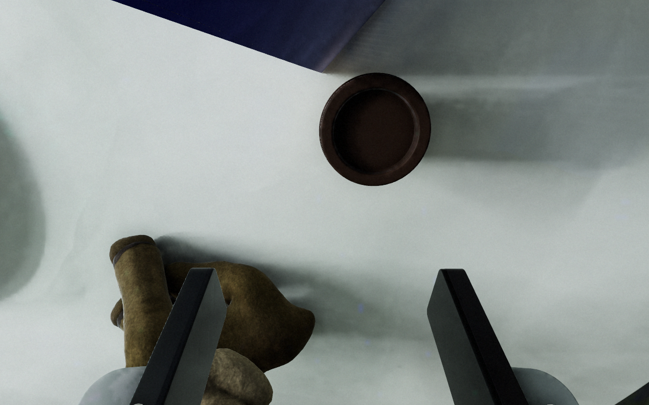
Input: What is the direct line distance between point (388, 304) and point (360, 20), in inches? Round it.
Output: 7 inches
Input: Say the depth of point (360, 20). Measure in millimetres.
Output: 153 millimetres
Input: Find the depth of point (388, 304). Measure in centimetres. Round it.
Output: 23 centimetres
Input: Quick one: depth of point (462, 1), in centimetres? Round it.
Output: 17 centimetres
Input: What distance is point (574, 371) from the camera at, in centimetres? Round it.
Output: 24 centimetres
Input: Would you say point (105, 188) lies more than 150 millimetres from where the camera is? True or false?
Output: True
